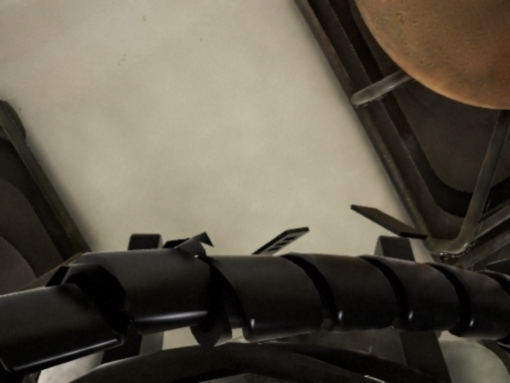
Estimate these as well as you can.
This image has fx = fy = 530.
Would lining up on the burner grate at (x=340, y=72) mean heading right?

yep

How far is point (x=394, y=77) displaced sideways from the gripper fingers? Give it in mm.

right by 69 mm

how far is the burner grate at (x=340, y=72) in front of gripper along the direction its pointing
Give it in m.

0.181 m

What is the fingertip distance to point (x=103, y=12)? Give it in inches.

8.4 in

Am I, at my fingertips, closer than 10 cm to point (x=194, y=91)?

nope

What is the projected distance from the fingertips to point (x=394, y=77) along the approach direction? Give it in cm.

15.4 cm

